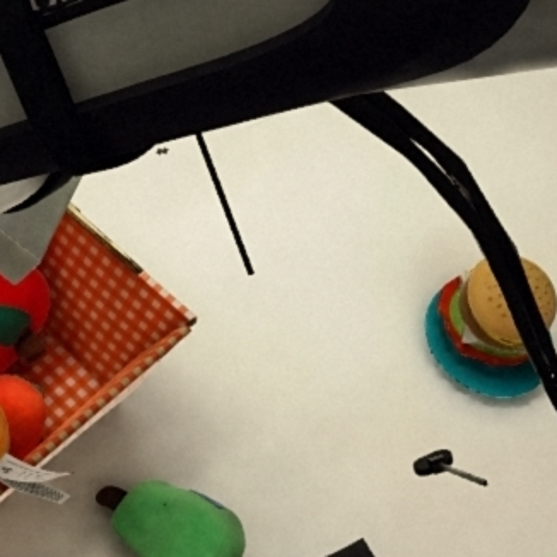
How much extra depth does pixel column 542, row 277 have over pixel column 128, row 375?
17.5 cm

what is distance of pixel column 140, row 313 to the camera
89.9 cm

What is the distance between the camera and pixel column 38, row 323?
90.5 cm

